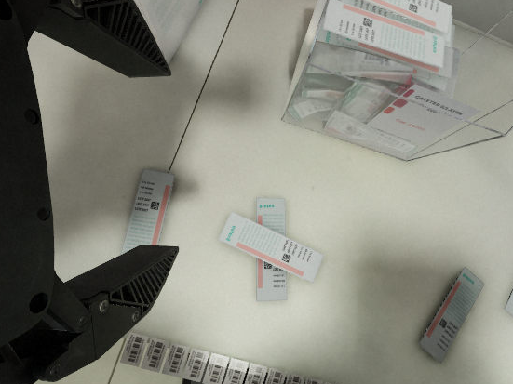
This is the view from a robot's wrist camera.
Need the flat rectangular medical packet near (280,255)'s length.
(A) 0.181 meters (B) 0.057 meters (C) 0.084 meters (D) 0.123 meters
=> D
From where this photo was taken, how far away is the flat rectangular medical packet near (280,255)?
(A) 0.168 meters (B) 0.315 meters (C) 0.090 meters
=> B
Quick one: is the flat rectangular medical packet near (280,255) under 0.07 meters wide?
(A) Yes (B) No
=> A
